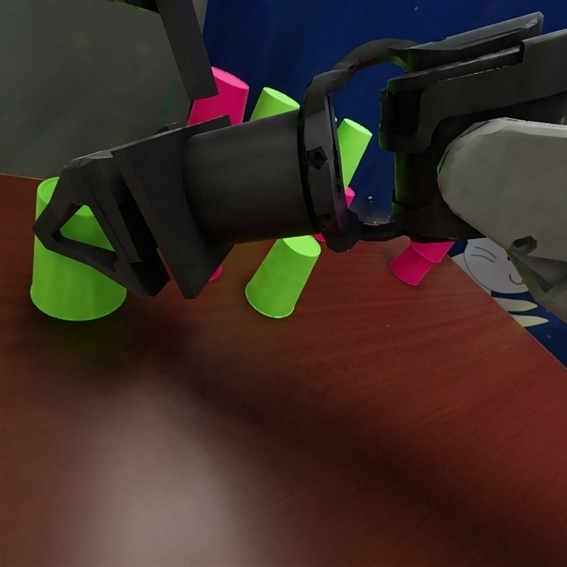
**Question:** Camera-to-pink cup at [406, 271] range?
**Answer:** roughly 498 millimetres

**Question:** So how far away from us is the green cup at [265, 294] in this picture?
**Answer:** roughly 304 millimetres

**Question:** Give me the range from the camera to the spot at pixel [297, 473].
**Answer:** roughly 219 millimetres

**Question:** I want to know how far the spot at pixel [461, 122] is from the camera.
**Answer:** roughly 96 millimetres

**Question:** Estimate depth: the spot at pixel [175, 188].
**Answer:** roughly 127 millimetres

